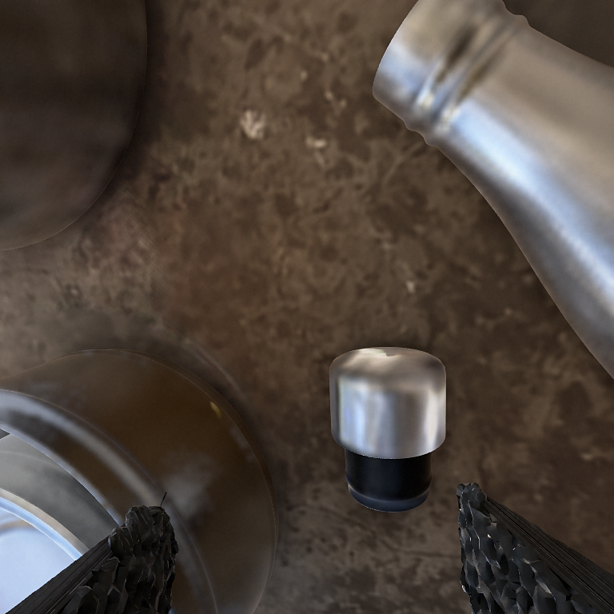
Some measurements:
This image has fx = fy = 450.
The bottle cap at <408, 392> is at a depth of 13 centimetres.
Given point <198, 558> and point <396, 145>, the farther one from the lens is point <396, 145>.
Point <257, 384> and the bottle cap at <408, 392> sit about 7 centimetres from each other.
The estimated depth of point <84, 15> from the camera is 13 centimetres.
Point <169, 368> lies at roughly 17 centimetres from the camera.
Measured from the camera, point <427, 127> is 11 centimetres away.
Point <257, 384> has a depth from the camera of 18 centimetres.
